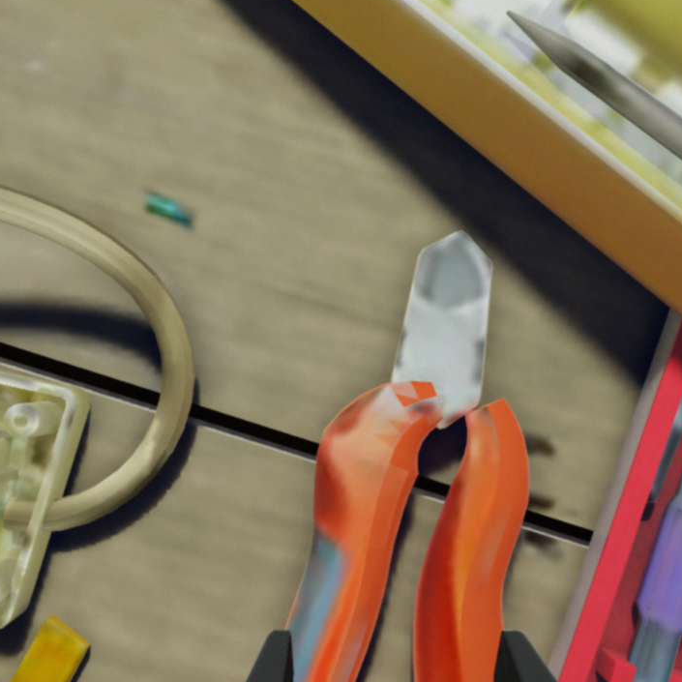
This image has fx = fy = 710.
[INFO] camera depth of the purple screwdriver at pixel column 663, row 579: 17.0 cm
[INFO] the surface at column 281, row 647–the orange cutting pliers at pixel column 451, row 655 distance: 6.8 cm
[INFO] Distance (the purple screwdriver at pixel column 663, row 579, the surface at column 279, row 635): 10.8 cm
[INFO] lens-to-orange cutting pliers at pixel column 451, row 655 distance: 15.8 cm
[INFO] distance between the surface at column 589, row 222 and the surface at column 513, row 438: 5.4 cm
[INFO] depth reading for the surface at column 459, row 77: 16.0 cm
